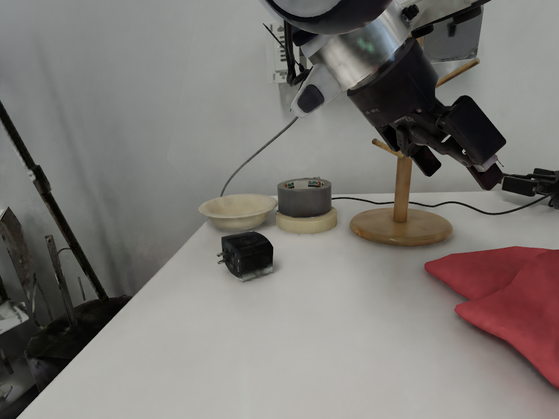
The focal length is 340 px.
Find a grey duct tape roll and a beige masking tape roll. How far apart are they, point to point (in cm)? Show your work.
Grey duct tape roll: at (313, 203), depth ≈ 61.2 cm
Beige masking tape roll: at (313, 228), depth ≈ 60.4 cm
Offset across the image ≈ 4.4 cm
Depth offset = 61.2 - 60.4 = 0.8 cm
Total distance = √(offset across the image² + depth offset²) = √(4.4² + 0.8²) = 4.5 cm
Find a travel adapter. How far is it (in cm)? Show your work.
Location: (236, 254)
Opposite edges: (217, 261), (273, 250)
Apparent span = √((273 - 217)² + (261 - 250)²) = 57 px
Actual span ≈ 8.2 cm
Distance from the camera = focal length · actual span / apparent span = 340 · 8.2 / 57 = 48.9 cm
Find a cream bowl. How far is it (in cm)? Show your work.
Location: (253, 214)
Opposite edges: (203, 214), (272, 209)
Apparent span = √((272 - 203)² + (214 - 209)²) = 69 px
Actual span ≈ 12.9 cm
Distance from the camera = focal length · actual span / apparent span = 340 · 12.9 / 69 = 63.6 cm
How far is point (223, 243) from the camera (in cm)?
48.9
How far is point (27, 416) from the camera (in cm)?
28.5
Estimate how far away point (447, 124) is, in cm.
29.9
